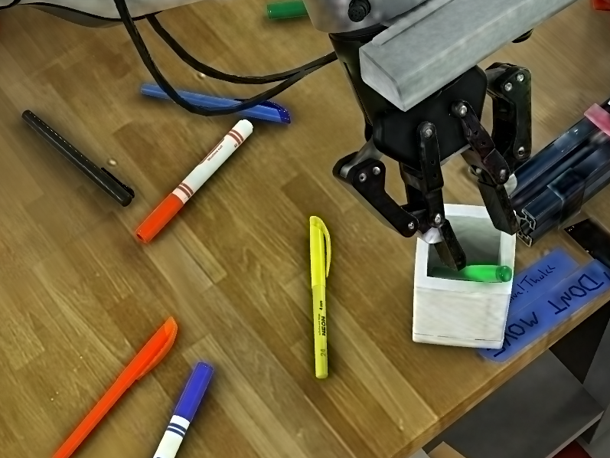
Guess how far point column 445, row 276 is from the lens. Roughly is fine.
around 81 cm

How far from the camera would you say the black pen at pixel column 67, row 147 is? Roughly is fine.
around 92 cm

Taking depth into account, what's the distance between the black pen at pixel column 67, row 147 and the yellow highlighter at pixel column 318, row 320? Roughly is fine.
around 27 cm

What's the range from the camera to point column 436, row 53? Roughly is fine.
around 53 cm

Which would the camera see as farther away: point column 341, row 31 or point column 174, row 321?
point column 174, row 321

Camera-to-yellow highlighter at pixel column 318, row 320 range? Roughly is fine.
around 83 cm

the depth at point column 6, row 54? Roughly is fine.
around 99 cm

